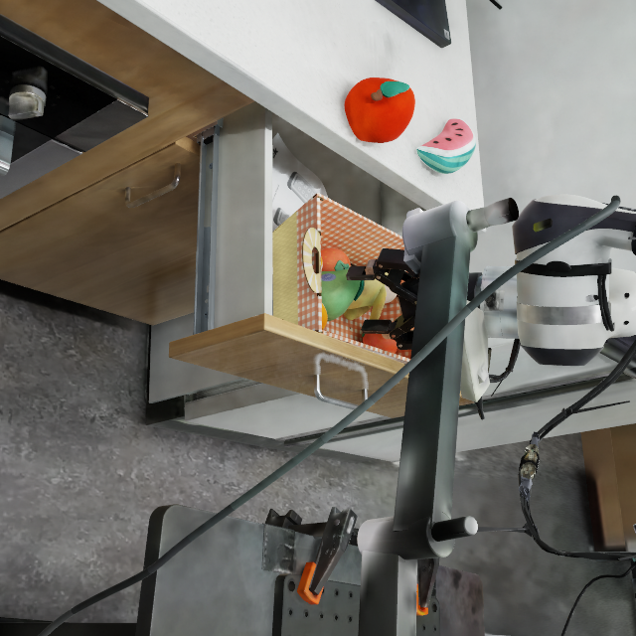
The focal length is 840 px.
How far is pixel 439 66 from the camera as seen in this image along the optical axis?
1.269m

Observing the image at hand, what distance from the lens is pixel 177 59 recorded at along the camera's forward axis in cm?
89.4

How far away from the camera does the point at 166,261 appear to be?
55.71 inches

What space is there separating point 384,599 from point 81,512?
1.341 meters

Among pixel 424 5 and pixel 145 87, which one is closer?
pixel 145 87

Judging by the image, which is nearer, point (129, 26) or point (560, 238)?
point (560, 238)

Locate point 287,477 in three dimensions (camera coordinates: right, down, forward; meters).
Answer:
(-0.077, 0.405, 2.121)

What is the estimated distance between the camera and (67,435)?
5.382ft

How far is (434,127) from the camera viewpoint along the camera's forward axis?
1209 millimetres

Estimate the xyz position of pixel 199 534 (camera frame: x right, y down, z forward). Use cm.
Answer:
(-6.9, 12.5, 48.3)

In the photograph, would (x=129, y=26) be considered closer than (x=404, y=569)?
No

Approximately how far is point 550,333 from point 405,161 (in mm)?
357

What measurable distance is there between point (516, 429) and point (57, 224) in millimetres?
1136

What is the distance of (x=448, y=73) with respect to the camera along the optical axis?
1289 mm

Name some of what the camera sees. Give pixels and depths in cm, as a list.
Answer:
- watermelon slice plush toy (450, 157): 114.0 cm
- oven knob (21, 93): 88.6 cm
- red plush toy (374, 97): 97.8 cm

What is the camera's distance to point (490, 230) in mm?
1354

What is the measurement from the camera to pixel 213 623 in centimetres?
78.7

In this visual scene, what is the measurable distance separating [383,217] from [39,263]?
0.584 metres
